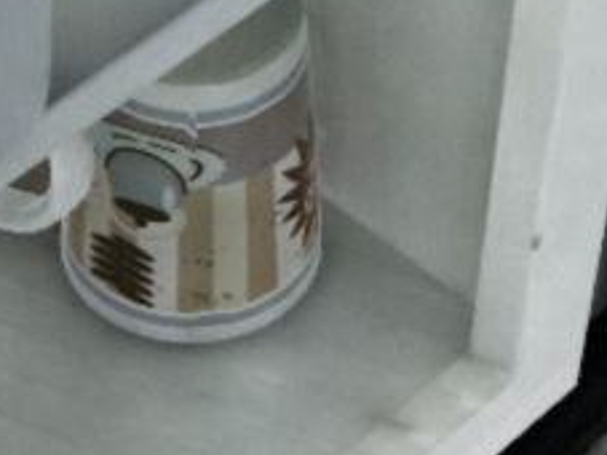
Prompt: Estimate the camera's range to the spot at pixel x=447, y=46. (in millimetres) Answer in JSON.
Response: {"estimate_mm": 863}

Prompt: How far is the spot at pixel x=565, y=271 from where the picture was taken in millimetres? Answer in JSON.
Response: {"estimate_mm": 894}

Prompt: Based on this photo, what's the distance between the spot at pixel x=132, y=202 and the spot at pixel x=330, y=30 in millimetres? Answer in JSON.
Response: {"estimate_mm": 89}

